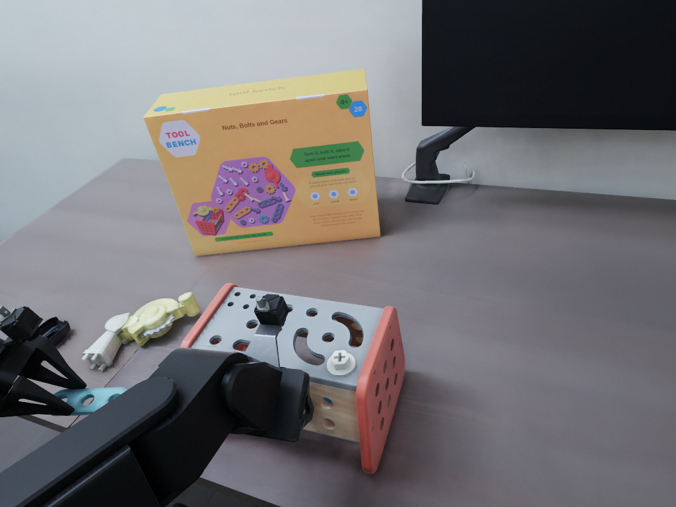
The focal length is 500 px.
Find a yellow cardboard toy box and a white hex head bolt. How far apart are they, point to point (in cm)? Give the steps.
Yellow cardboard toy box: pixel (318, 179), depth ≈ 92.7 cm
White hex head bolt: pixel (340, 362), depth ≈ 54.9 cm
Gap across the image ≈ 26.0 cm
Depth gap = 92.7 - 54.9 = 37.8 cm
Total distance = sqrt(gap across the image^2 + depth gap^2) = sqrt(26.0^2 + 37.8^2) = 45.9 cm
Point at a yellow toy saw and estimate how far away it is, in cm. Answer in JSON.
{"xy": [152, 316], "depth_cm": 83.4}
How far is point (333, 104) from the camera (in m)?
0.84
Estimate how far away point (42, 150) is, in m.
1.69
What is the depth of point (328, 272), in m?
0.94
